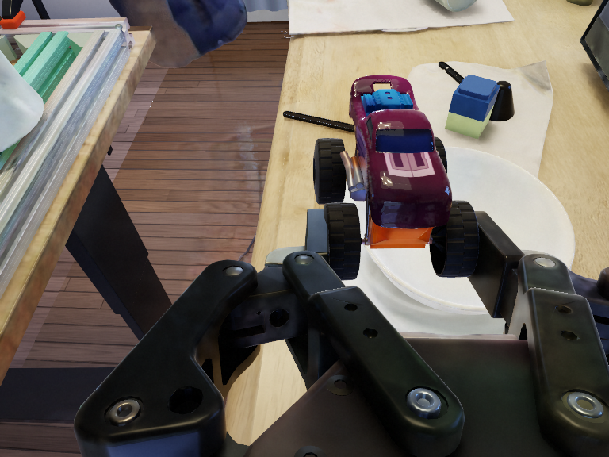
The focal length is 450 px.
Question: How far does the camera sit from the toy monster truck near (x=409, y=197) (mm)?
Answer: Roughly 135 millimeters.

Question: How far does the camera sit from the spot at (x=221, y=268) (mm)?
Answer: Roughly 116 millimeters.

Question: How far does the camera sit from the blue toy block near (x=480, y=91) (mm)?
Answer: Roughly 386 millimeters.

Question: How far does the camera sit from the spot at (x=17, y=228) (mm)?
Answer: Roughly 411 millimeters.

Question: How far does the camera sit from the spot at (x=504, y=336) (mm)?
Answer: Roughly 97 millimeters.

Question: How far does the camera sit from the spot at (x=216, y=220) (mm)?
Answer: Roughly 1585 millimeters.

